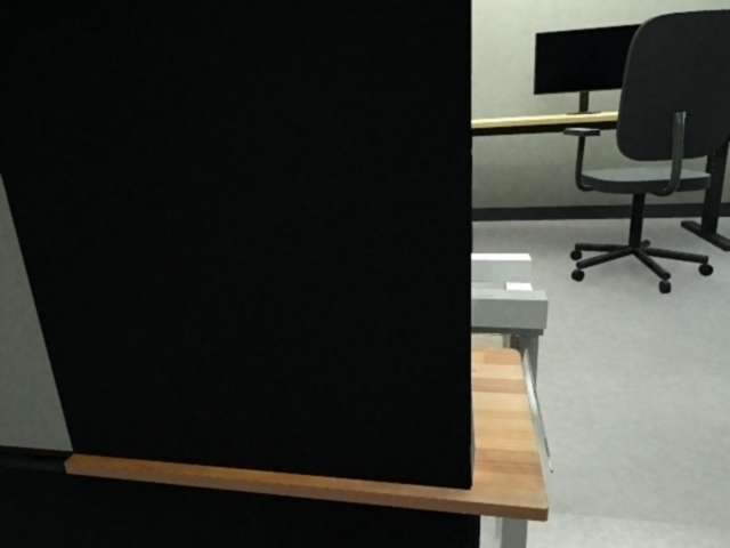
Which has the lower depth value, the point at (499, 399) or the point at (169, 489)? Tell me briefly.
the point at (169, 489)
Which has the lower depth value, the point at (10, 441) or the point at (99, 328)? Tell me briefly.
the point at (99, 328)
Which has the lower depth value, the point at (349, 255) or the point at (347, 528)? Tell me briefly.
the point at (349, 255)
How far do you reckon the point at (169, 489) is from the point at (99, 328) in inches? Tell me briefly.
Somewhere around 5.7 in.
